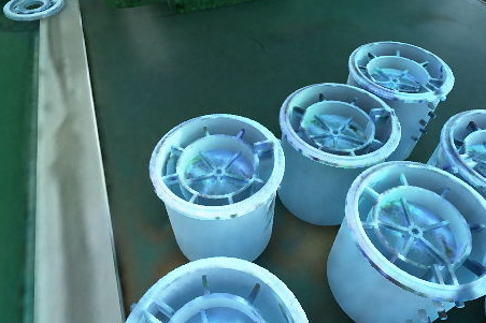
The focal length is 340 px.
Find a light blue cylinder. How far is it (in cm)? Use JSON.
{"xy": [457, 241], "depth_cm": 12.6}
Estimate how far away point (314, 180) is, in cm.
15.4
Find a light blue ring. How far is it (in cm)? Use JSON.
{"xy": [12, 12], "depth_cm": 31.5}
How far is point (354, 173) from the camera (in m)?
0.145
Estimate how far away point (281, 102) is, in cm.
24.7
